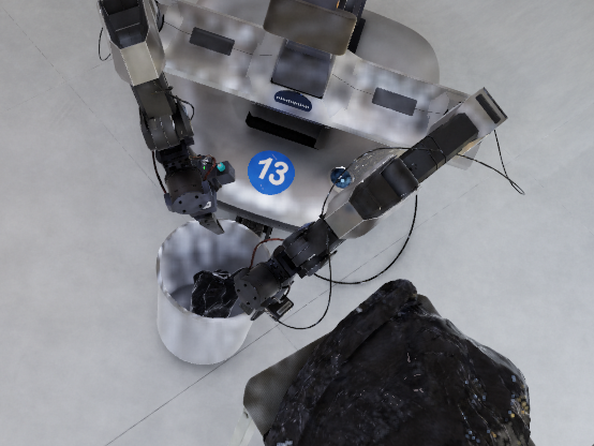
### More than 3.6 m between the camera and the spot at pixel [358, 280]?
no

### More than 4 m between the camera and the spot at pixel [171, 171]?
no

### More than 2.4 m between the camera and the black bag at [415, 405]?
no

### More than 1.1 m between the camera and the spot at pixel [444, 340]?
yes

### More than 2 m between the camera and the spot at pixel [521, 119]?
yes

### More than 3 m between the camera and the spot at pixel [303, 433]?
no

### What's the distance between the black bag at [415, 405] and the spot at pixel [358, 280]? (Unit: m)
0.73 m

